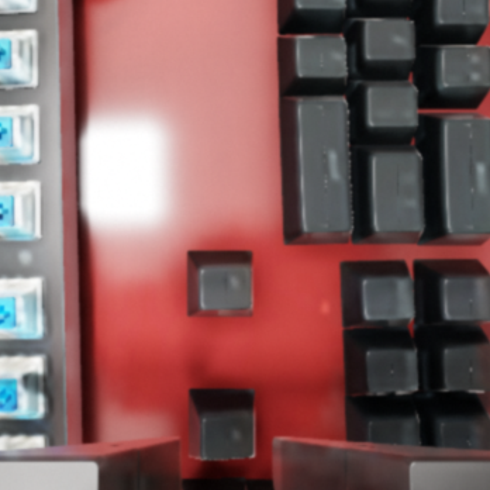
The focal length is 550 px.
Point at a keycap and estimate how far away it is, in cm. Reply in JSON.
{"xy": [228, 417], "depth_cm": 14.3}
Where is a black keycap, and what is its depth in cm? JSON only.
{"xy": [369, 294], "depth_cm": 14.5}
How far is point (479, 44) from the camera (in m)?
0.16
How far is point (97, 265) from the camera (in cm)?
15.5
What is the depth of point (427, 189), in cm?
15.1
